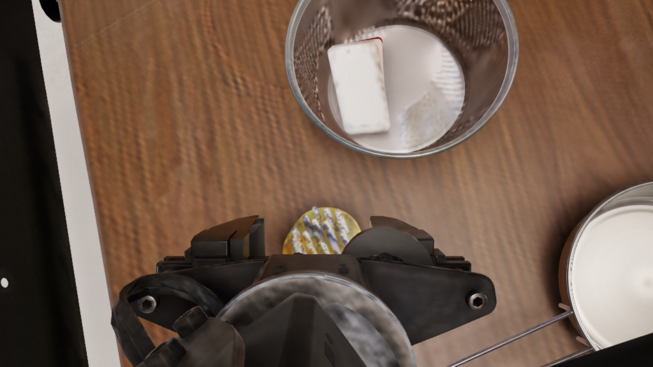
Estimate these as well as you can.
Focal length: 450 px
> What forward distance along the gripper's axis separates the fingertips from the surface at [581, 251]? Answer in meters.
0.050 m
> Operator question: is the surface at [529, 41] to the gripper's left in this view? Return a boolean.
False
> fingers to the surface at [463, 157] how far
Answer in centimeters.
11.6 cm
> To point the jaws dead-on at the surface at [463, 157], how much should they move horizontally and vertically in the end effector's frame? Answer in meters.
0.083 m right, 0.034 m up
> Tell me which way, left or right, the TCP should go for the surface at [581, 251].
Right
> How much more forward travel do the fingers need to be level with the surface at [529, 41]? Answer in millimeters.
86 mm
